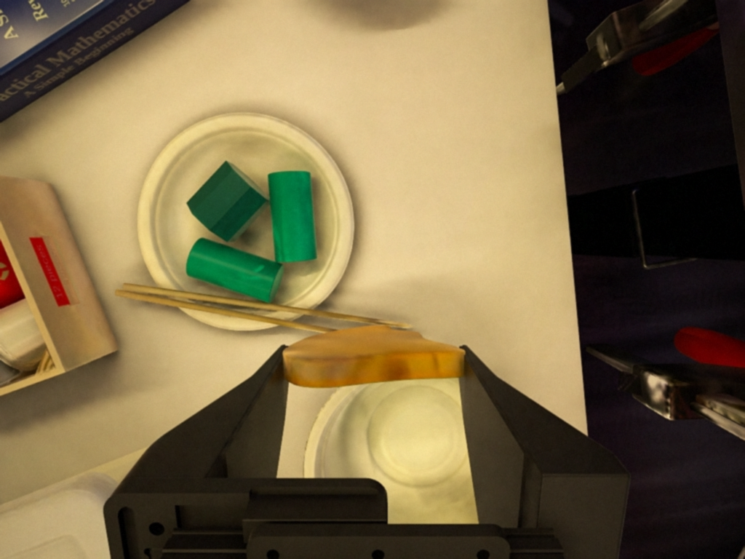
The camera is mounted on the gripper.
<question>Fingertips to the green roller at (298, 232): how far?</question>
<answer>15.5 cm</answer>
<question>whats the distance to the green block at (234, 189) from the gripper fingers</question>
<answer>17.5 cm</answer>
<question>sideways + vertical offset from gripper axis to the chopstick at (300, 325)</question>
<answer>left 5.1 cm, down 3.7 cm</answer>
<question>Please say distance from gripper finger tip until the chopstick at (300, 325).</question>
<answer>15.6 cm</answer>
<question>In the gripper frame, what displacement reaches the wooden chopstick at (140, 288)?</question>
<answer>left 16.2 cm, down 1.2 cm, forward 14.8 cm</answer>
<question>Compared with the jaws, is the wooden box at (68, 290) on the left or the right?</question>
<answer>left</answer>
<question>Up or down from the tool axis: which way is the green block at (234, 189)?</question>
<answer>up</answer>
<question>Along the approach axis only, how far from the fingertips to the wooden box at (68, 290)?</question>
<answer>14.1 cm</answer>
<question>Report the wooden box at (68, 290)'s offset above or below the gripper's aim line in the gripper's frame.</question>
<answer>down 1.1 cm</answer>
